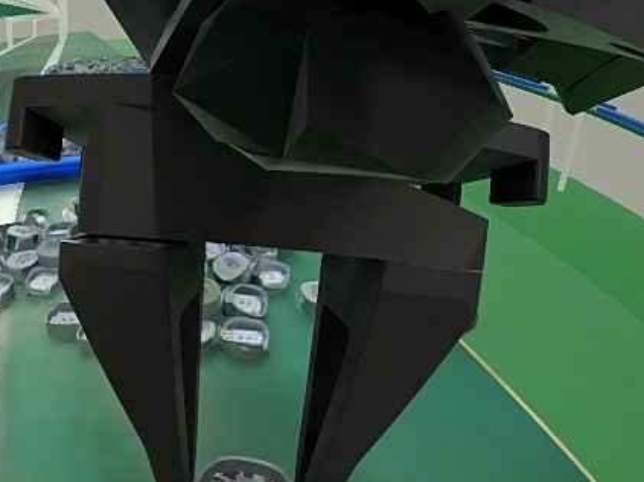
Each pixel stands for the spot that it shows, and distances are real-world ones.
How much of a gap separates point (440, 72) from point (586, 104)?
1.216 ft

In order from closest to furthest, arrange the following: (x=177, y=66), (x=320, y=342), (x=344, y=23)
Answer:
1. (x=344, y=23)
2. (x=177, y=66)
3. (x=320, y=342)

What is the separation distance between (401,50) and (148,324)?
0.069 metres

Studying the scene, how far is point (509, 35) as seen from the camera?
0.729 ft

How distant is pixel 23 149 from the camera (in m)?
0.073

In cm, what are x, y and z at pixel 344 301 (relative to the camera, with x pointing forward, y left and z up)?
(10.3, -0.5, -1.3)

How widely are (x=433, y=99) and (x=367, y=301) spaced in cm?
6.7

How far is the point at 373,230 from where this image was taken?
0.261 ft

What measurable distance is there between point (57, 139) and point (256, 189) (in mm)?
44

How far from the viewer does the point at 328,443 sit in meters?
0.092

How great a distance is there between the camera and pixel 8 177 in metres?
0.469

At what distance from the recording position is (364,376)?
8.5 cm

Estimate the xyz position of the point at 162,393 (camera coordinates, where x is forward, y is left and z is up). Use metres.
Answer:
(0.083, 0.029, -0.028)

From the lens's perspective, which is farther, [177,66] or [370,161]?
[177,66]

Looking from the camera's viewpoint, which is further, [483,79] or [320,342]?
[320,342]

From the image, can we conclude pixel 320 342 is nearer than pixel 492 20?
No

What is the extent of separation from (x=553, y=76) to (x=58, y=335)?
0.339 m

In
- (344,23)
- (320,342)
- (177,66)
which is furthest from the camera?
(320,342)

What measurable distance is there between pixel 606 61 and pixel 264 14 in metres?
0.322

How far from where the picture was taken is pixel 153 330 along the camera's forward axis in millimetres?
77

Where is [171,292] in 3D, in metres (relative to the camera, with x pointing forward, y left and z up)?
(0.078, 0.025, -0.008)

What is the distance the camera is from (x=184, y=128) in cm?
7.5

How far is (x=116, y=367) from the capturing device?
7.9cm
